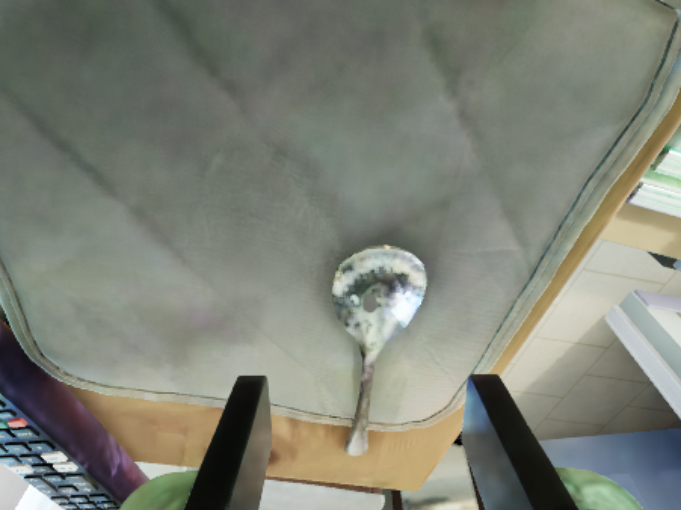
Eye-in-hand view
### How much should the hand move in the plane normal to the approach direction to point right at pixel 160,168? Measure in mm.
left by 64 millimeters / up by 54 millimeters

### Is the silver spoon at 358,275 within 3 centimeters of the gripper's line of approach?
yes

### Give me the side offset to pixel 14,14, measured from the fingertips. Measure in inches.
left by 3.5 inches

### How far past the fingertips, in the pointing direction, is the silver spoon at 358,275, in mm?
~52 millimeters

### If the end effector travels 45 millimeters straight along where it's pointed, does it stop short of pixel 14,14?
no

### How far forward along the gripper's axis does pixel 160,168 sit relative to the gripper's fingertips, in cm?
~4.5 centimeters

